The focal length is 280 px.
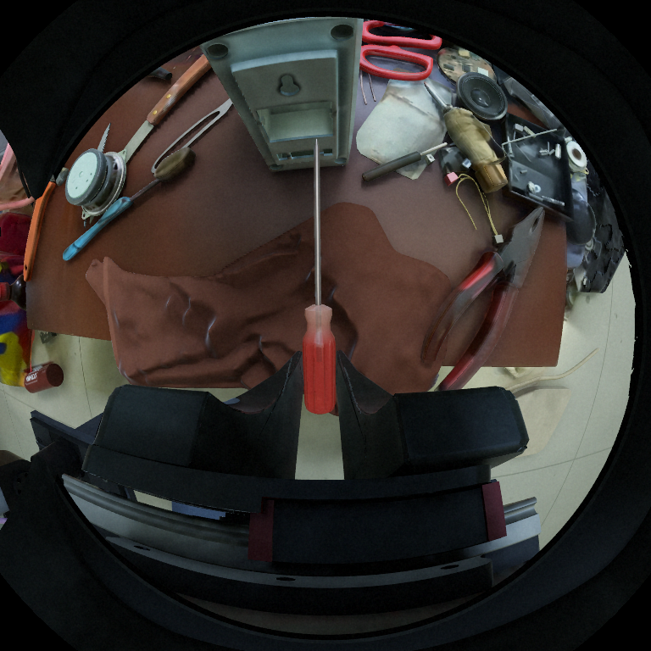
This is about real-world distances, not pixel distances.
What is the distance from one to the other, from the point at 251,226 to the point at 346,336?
0.407 feet

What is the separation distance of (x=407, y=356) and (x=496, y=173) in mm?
177

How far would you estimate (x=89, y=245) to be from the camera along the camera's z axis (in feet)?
0.76

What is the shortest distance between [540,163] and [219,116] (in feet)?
1.08

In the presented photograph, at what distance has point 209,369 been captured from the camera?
0.23m

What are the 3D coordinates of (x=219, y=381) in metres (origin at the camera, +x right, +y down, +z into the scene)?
(-0.097, 0.051, 0.242)

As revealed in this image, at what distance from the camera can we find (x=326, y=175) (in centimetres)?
21.7

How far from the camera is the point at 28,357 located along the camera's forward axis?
469mm

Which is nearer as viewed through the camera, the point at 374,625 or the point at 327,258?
the point at 374,625

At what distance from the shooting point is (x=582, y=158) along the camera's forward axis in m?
0.21

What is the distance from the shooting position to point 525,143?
0.20m

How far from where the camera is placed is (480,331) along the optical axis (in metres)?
0.22

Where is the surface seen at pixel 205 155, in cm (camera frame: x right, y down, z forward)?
(-11.4, -16.1, 21.7)

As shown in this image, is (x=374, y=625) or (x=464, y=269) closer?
(x=374, y=625)

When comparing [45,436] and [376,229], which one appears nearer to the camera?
[376,229]

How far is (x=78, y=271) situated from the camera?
0.24m

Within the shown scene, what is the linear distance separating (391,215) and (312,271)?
0.09 metres

